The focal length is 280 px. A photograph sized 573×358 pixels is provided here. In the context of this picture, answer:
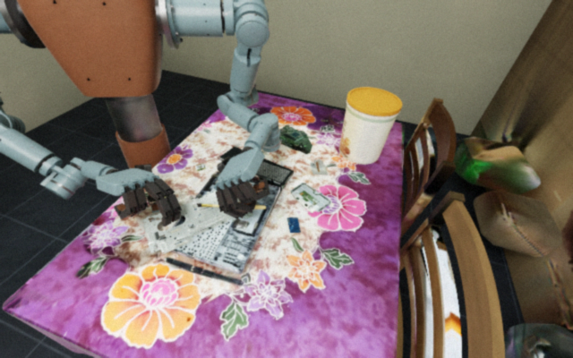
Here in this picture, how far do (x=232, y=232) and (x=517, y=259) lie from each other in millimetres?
1721

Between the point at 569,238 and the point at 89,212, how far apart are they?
258.2 centimetres

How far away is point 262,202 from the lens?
32.18 inches

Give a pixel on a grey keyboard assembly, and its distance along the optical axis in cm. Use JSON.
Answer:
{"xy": [230, 251], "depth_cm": 68.9}

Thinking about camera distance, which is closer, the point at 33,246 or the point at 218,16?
the point at 218,16

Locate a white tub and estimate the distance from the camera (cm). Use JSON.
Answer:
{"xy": [369, 127], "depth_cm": 90.2}

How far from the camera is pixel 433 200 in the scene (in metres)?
2.020

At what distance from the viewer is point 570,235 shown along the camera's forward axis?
4.197 ft

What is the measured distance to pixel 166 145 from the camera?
1004mm

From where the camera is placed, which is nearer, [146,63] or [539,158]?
[146,63]

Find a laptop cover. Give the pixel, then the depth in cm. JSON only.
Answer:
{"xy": [250, 223], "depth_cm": 77.1}

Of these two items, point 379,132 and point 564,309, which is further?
point 564,309

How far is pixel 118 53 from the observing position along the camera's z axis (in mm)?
707

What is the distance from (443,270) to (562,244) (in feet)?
3.938

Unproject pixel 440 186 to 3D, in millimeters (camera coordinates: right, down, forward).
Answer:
(415, 21, 750)

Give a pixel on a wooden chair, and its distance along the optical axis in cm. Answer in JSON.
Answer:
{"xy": [483, 331], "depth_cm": 42.6}

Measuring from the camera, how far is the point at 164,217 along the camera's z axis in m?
0.673

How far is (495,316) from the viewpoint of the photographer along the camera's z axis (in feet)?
1.400

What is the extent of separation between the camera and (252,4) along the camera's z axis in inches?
29.30

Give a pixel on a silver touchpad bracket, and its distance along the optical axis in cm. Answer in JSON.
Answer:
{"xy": [315, 201], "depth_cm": 85.8}

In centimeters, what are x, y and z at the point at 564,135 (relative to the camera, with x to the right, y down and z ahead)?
(149.1, -23.3, 148.8)

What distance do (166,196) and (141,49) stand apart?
15.19 inches
